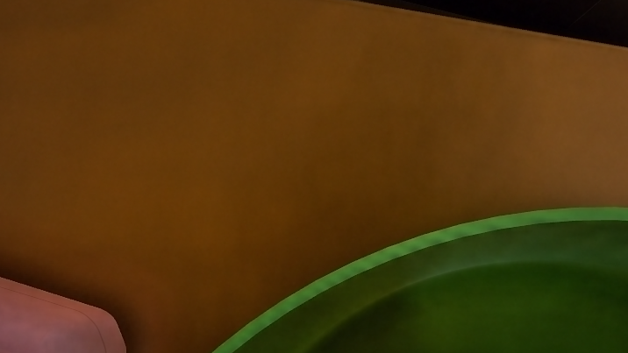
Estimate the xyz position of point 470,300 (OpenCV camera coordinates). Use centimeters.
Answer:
(2.5, 2.0, 12.2)

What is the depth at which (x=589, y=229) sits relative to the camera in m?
0.085

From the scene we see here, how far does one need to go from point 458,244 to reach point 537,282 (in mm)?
41

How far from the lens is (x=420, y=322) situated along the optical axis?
4.82 inches

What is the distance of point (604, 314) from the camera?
12.1 centimetres

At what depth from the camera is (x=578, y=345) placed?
0.396 feet

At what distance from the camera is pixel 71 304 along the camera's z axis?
115 millimetres

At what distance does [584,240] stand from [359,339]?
0.044 m

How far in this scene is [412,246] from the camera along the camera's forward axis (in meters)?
0.078

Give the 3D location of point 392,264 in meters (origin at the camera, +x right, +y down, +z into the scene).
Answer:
(0.009, 0.010, 0.085)

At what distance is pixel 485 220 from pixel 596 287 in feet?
0.170

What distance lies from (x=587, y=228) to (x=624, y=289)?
4.1 cm

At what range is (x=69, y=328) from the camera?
105mm

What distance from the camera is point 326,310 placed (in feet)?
0.305

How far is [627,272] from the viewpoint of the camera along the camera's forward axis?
11.0 centimetres

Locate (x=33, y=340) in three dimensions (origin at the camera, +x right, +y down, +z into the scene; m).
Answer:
(-0.036, 0.021, 0.102)

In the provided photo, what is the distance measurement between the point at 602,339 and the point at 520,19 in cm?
67.6

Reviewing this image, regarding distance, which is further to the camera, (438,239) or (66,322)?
(66,322)

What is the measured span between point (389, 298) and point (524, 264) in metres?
0.021
